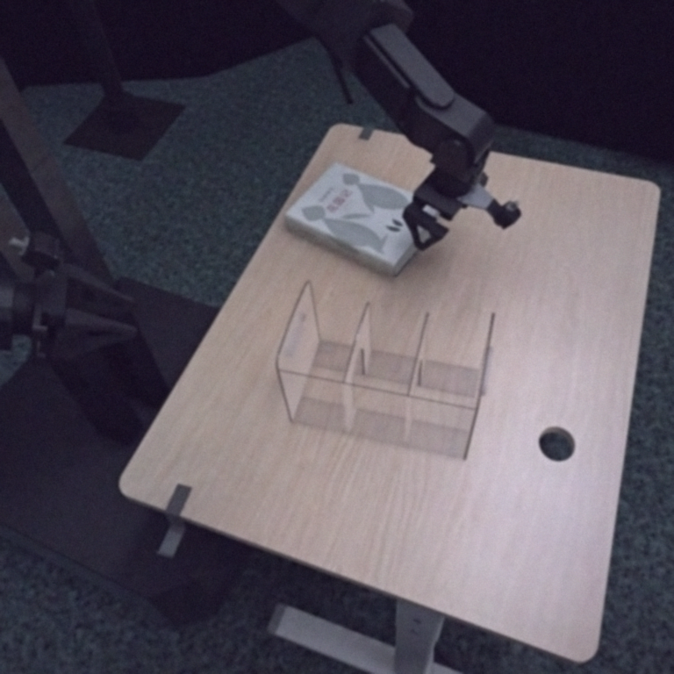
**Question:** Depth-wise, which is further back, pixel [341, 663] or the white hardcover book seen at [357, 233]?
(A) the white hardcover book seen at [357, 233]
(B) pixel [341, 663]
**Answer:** (B) pixel [341, 663]

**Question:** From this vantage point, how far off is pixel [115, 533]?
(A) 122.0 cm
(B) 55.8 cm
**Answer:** (A) 122.0 cm

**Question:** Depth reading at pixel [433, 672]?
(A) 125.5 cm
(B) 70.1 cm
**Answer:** (A) 125.5 cm

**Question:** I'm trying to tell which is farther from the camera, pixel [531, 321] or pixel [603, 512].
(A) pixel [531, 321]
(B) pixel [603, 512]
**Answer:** (A) pixel [531, 321]

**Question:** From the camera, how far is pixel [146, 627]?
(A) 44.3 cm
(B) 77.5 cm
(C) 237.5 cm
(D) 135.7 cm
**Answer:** (D) 135.7 cm

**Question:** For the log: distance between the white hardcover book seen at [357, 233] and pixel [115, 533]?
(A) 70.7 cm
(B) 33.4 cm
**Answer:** (A) 70.7 cm

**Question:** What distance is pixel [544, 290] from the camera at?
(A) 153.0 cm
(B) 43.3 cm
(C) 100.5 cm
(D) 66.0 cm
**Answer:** (C) 100.5 cm

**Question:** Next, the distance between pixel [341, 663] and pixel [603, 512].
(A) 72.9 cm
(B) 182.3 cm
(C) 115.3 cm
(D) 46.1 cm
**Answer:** (A) 72.9 cm

